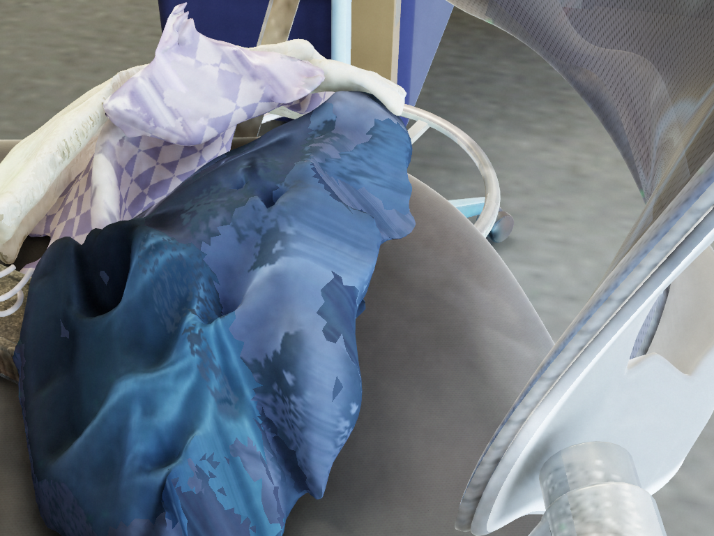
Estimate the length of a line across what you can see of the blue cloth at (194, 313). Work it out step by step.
Real size: about 17.3 cm
Opposite edges: (24, 313), (361, 313)
Size in pixels = 361 - 24 = 337 px
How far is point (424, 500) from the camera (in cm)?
46.2
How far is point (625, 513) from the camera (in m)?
0.19
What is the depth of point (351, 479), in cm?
47.0
